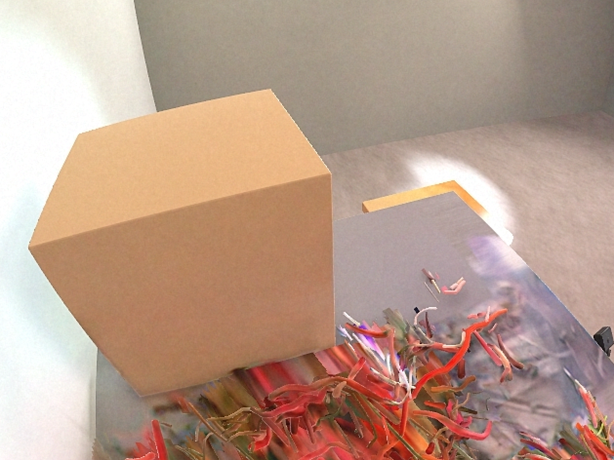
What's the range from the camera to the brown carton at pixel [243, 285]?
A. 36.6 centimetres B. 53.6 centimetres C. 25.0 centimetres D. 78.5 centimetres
A. 36.6 centimetres
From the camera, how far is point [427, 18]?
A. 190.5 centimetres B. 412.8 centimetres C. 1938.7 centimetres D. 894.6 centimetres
A. 190.5 centimetres
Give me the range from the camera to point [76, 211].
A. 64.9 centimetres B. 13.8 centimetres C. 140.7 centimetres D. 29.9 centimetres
D. 29.9 centimetres
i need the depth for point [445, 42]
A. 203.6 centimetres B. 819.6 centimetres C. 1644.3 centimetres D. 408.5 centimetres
A. 203.6 centimetres
